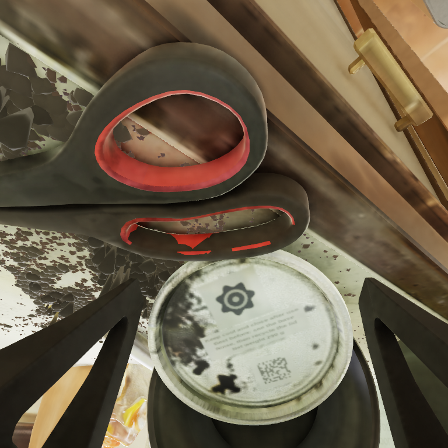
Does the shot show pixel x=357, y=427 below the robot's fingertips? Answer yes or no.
yes
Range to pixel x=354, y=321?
19.2 cm
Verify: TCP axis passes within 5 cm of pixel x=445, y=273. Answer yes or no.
no
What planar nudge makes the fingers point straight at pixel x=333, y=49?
right 6.6 cm; up 8.3 cm
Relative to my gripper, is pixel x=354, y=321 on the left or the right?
right
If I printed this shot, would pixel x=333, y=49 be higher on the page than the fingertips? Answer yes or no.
yes
